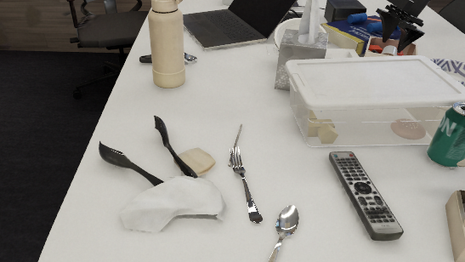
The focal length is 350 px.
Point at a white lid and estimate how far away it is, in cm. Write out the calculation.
Pixel: (394, 74)
Opposite edges: (291, 85), (455, 80)
Span in the image = sqrt((455 - 291)^2 + (85 - 80)^2) = 164 px
True span ≈ 34.0 cm
Depth = focal length * true span / span in the image = 350 * 34.0 / 164 = 72.6 cm
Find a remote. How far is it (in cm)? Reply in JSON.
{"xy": [376, 209], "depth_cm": 59.2}
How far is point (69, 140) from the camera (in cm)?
202.0
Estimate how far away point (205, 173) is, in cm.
69.8
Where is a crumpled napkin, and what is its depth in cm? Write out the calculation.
Pixel: (144, 214)
Opposite edges: (121, 211), (221, 194)
Span in the image = sqrt((221 - 121)^2 + (211 - 194)^2) = 101 px
True span ≈ 17.2 cm
Depth = focal length * true span / span in the image = 350 * 17.2 / 101 = 59.6 cm
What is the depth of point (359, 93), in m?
0.713
